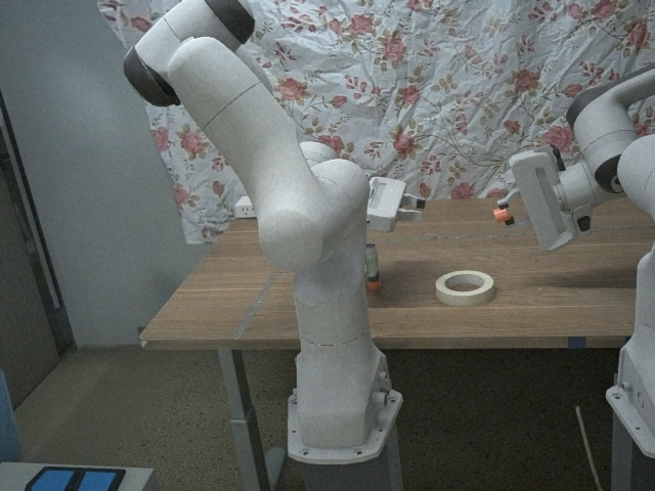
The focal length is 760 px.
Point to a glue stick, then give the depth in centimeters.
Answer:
(370, 273), 158.5 centimeters

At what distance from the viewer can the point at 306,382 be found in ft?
3.736

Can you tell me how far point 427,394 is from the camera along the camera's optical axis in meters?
2.700

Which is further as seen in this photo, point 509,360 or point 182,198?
point 509,360

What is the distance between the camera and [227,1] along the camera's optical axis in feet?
3.586

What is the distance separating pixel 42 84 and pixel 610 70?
208.2cm

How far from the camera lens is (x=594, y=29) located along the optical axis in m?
1.812

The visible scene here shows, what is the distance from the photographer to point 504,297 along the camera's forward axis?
1.495 m

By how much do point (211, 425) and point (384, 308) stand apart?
138.8cm

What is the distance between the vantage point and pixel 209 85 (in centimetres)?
102.8

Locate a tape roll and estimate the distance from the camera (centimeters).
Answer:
(481,296), 147.6 centimeters

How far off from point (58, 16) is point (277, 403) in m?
1.631

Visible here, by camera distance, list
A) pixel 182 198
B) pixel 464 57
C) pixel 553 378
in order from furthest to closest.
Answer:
pixel 553 378 → pixel 182 198 → pixel 464 57

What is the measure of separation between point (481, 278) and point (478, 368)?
1356mm

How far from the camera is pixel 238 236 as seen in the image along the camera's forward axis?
6.499ft

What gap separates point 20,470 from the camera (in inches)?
90.86

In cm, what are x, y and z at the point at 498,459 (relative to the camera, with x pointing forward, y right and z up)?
(233.4, 52.9, -66.1)

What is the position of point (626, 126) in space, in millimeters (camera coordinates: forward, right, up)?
(1296, 513, 204)

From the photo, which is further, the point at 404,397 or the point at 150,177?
the point at 150,177
